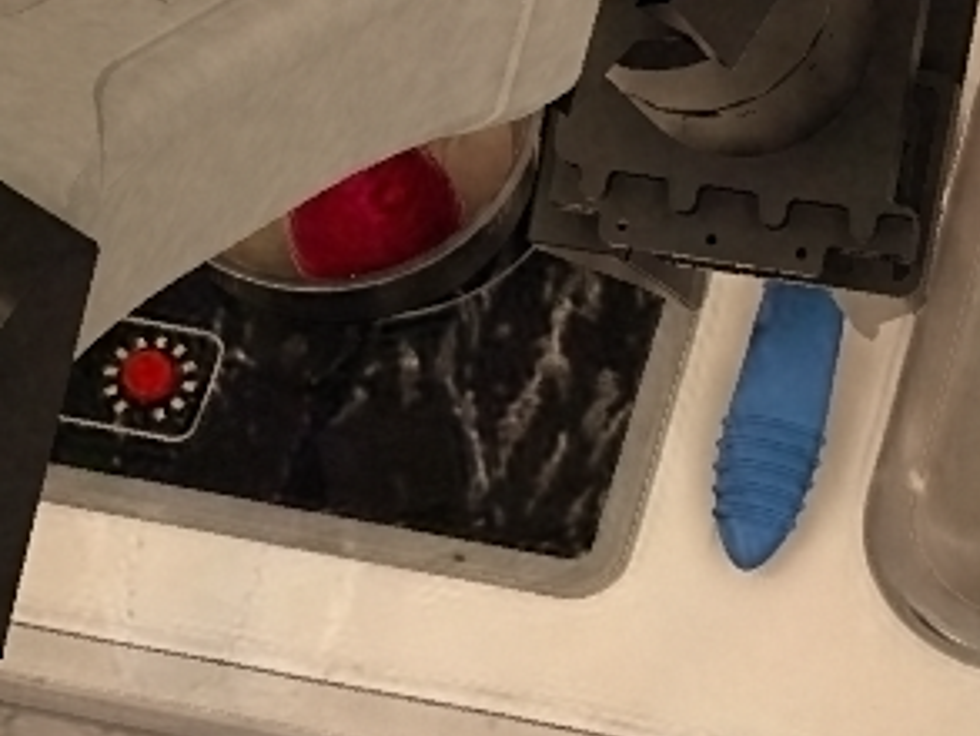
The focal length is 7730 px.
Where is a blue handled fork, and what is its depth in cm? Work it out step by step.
Location: (780, 389)
Edge pixels: (723, 419), (822, 436)
Size in the image = sqrt((822 - 723)**2 + (436 - 419)**2) = 100 px
True size ~ 2.3 cm
Distance from the camera = focal length * true size / size in the image = 7730 * 2.3 / 100 = 177.8 cm
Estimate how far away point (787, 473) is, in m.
1.775
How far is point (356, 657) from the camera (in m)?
1.775
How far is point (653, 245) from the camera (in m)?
1.672
